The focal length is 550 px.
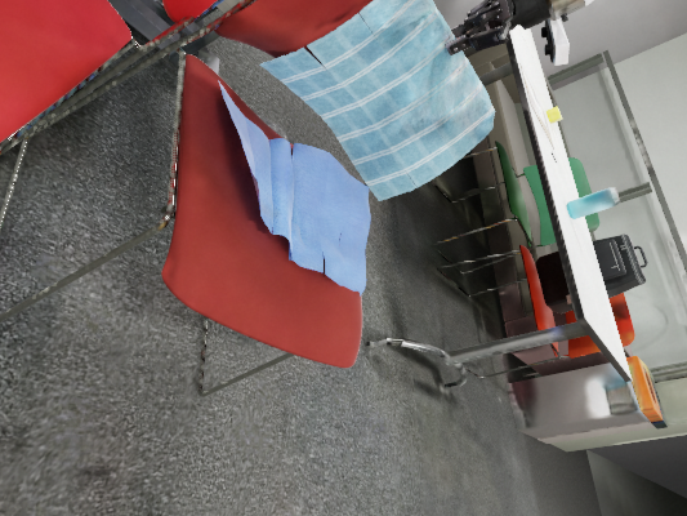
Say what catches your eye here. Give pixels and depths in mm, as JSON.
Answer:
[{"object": "blue cloth", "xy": [322, 190], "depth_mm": 995}, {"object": "light blue striped towel", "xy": [420, 97], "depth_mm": 990}, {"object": "light blue cylinder", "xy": [602, 204], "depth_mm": 1820}, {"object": "dark red chair", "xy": [222, 249], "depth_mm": 739}, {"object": "green chair", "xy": [507, 168], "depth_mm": 2657}]

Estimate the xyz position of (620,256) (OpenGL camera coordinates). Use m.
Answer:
(1.217, 0.008, -2.356)

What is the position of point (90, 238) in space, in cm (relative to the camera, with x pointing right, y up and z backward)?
(-50.5, 4.0, -113.0)

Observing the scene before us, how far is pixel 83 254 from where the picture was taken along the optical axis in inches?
43.47

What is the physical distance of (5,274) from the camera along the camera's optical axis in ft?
3.18

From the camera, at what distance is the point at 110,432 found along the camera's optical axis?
103.8 cm

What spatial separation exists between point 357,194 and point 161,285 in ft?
1.64

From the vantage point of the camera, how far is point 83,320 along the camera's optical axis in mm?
1061

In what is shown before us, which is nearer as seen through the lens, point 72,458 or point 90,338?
point 72,458

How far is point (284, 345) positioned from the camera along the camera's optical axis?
0.82m

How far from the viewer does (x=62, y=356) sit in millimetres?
1007

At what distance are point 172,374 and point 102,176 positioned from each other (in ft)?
1.47

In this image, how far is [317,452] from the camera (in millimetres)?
1522

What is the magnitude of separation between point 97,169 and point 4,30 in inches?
24.45

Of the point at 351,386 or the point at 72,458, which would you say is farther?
the point at 351,386

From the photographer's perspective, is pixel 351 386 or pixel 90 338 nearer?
pixel 90 338

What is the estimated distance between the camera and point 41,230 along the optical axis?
1.05m

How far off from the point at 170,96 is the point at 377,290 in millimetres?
1033
